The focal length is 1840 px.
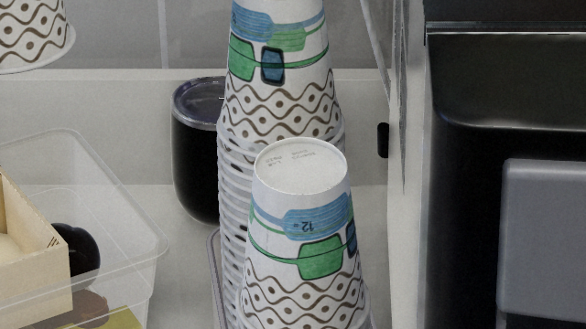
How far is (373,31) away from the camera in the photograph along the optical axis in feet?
4.971

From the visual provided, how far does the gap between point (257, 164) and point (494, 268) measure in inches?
10.07

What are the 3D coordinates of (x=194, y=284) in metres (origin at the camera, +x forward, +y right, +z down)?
(1.505, -0.080, 0.098)

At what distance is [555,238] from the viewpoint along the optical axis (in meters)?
0.910

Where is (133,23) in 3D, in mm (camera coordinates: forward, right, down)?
(1553, -135, -119)

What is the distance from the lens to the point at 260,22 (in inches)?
46.99

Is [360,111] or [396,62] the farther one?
[360,111]

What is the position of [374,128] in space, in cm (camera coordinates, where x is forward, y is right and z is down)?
(158.5, 7.0, -3.1)

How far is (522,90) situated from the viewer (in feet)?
2.983

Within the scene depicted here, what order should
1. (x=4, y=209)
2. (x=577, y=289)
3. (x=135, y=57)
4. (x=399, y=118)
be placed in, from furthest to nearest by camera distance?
(x=135, y=57) > (x=4, y=209) > (x=399, y=118) > (x=577, y=289)

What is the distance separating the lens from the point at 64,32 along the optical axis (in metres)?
1.138

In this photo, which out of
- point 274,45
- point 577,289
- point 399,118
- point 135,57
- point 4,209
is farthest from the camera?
point 135,57

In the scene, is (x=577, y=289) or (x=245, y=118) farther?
(x=245, y=118)

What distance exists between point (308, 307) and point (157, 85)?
45.0 cm

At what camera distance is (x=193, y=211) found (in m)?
1.551

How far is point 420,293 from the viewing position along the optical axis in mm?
1014

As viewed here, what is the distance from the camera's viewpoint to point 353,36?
5.101ft

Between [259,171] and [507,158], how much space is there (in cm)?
28.0

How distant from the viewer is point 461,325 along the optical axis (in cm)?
95.7

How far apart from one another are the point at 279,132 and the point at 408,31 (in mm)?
114

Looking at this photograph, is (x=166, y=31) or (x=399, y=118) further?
(x=166, y=31)

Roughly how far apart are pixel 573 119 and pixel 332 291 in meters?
0.310

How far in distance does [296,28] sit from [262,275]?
0.164m
